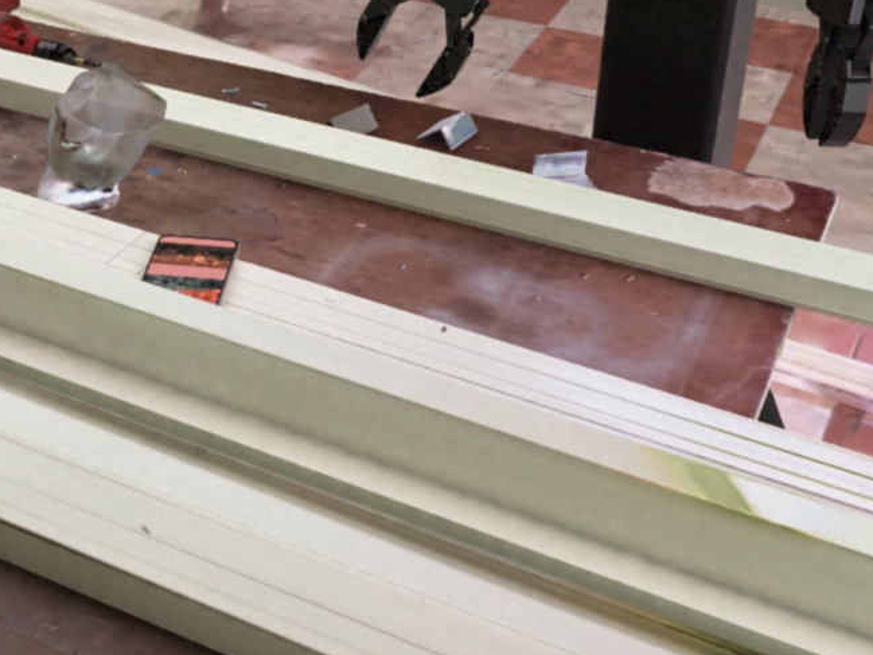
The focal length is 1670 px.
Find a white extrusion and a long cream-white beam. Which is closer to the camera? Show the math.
White extrusion: pixel (249, 378), depth: about 129.3 cm
Long cream-white beam: pixel (198, 127), depth: about 175.2 cm
Comparison: 129.3 < 175.2
Closer: white extrusion
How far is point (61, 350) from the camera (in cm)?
138.8
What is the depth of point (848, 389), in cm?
273.6
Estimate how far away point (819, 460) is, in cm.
127.2
